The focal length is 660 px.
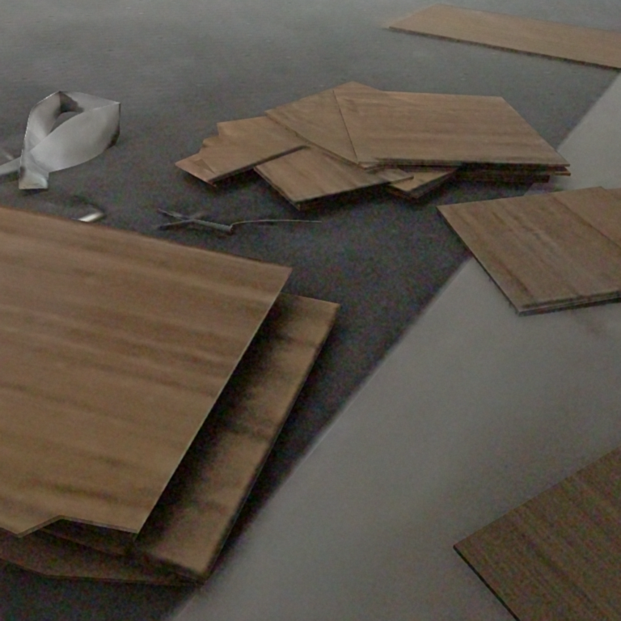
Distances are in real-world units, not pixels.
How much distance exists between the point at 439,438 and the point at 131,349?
0.13 metres

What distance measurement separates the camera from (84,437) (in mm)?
222

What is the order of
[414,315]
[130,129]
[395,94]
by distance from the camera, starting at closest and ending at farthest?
1. [414,315]
2. [130,129]
3. [395,94]

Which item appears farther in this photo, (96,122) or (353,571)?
(96,122)

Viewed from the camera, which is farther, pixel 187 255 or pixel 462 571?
pixel 187 255

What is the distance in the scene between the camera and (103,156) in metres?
0.48

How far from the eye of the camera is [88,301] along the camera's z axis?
0.28 metres

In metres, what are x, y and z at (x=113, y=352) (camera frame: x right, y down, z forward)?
(-0.077, 0.017, 0.257)

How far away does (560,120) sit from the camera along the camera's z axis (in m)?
0.57

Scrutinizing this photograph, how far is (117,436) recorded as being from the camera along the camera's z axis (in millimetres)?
223

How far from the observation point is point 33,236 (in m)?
0.33

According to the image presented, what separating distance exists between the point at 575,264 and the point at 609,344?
0.218 ft

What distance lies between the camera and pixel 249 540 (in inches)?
9.00

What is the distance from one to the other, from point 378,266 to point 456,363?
3.49 inches

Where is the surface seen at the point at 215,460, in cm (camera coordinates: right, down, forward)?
(-3.5, 5.5, 24.1)

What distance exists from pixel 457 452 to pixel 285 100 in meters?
0.42

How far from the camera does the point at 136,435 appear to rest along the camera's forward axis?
223mm

